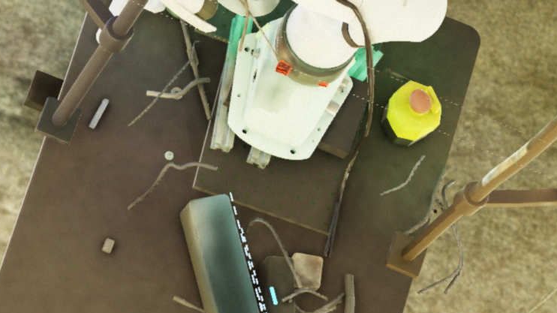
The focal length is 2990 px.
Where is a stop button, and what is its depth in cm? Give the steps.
Position in the image: (400, 130)
Edge pixels: (396, 91), (426, 135)
Apparent size = √((426 - 396)² + (135 - 91)²) = 53 px
Actual size ≈ 8.6 cm
Distance = focal length · actual size / apparent size = 2990 · 8.6 / 53 = 485.2 cm
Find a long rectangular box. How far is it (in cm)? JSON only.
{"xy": [212, 241], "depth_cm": 447.8}
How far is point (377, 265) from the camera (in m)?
4.610
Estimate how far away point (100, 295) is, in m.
4.471
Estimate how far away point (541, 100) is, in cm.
560.7
